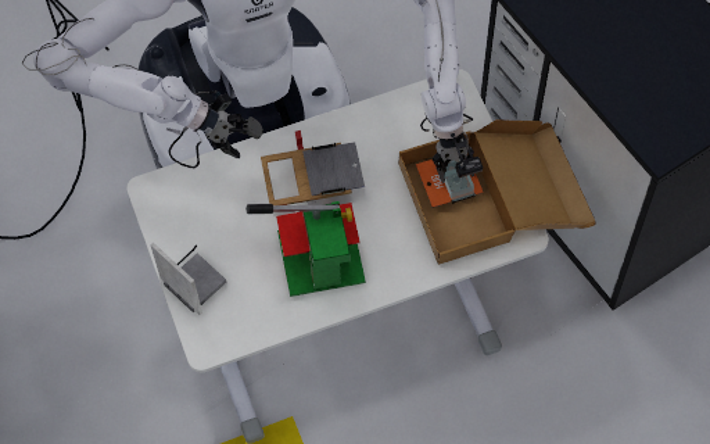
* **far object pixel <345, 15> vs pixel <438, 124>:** pixel <345, 15>
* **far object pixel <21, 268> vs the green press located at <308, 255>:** pixel <21, 268>
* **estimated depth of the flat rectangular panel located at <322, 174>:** 4.2 m
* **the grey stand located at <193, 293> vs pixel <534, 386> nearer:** the grey stand located at <193, 293>
